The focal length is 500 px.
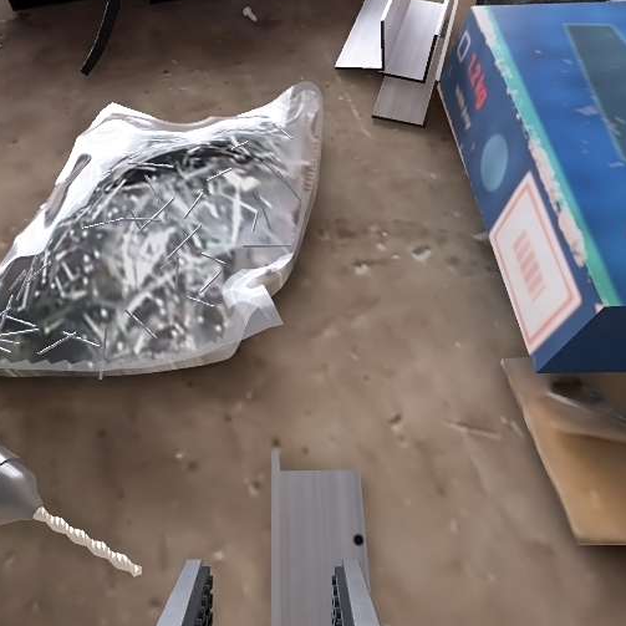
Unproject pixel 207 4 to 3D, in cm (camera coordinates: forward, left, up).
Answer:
(35.2, 7.9, 23.1)

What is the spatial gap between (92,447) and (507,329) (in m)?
0.186

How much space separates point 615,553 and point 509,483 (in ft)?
0.132

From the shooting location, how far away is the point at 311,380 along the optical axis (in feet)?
0.711

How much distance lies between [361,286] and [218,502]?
11.4 cm

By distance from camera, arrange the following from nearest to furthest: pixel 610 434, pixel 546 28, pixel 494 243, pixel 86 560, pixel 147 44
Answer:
pixel 86 560
pixel 610 434
pixel 494 243
pixel 546 28
pixel 147 44

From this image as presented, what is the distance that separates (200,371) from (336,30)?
266 mm

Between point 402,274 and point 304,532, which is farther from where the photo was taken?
point 402,274

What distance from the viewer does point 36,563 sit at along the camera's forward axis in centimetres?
18.0

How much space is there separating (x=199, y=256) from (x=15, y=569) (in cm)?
13.6

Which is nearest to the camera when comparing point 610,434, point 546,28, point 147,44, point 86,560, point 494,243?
point 86,560

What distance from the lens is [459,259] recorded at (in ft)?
0.819

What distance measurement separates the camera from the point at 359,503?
19.2 cm

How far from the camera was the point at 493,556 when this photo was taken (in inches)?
7.41

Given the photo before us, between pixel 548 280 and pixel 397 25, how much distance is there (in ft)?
0.721

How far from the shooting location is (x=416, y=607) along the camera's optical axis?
180 millimetres

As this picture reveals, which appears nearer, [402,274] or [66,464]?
[66,464]

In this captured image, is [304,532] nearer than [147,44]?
Yes

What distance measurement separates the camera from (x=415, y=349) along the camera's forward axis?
0.226 metres

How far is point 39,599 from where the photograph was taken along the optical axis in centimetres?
17.5

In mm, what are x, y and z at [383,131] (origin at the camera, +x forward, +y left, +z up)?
(292, -42, 110)

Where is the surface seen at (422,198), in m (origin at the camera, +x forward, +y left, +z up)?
(0.268, -0.059, 0.063)

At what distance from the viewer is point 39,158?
0.273 m
